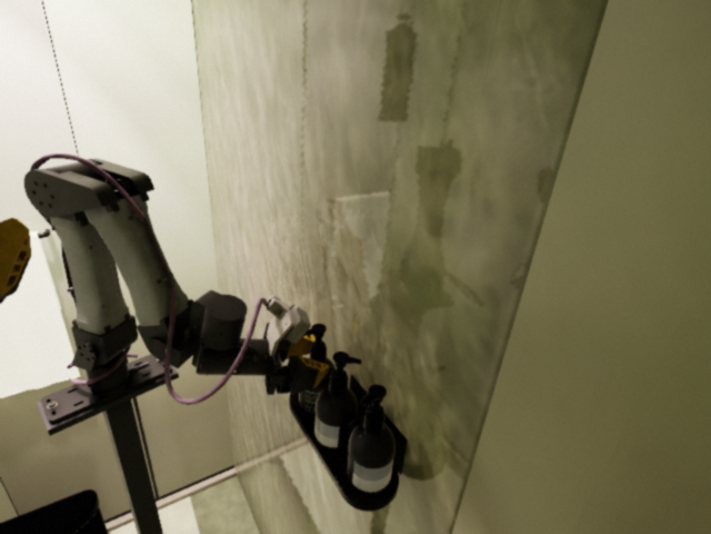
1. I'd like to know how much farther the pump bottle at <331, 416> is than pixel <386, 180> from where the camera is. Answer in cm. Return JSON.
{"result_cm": 9.7}
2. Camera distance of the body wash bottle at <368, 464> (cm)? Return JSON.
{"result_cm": 55.5}
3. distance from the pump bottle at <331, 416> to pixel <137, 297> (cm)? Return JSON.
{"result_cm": 33.4}
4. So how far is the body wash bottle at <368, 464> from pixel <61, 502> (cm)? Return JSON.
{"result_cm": 153.9}
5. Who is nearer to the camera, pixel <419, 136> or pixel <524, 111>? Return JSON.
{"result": "pixel <524, 111>"}
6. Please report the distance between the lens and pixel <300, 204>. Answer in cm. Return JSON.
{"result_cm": 75.1}
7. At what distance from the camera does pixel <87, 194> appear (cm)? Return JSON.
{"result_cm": 50.0}
